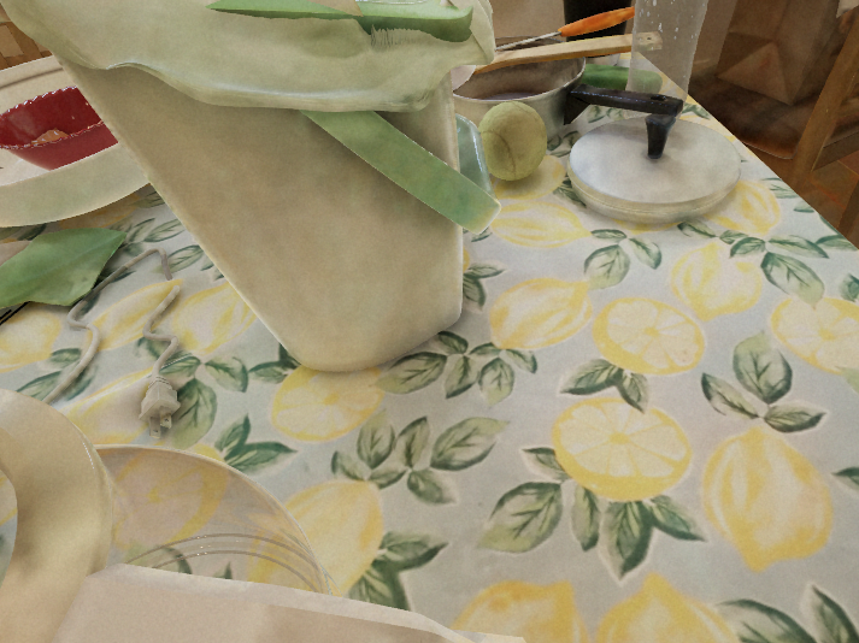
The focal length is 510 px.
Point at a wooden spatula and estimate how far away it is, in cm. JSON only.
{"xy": [615, 42], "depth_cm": 52.7}
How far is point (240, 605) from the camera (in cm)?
7.7
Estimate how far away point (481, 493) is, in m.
0.300
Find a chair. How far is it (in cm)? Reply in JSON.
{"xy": [827, 127], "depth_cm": 102.8}
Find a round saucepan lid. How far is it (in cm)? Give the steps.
Position in the image: (651, 164)
Edges: (566, 169), (740, 169)
Span in pixels = 740 - 566 = 174 px
Actual span ≈ 15.0 cm
Distance from the camera = focal length × actual span / span in pixels = 510 × 15.0 / 174 = 44.0 cm
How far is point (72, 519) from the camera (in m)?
0.091
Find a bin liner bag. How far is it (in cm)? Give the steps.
Position in the image: (349, 63)
Edges: (61, 55), (494, 55)
Span in pixels = 494 - 61 = 433 px
Actual span ≈ 16.0 cm
Distance from the camera = focal length × actual span / span in pixels = 510 × 16.0 / 433 = 18.8 cm
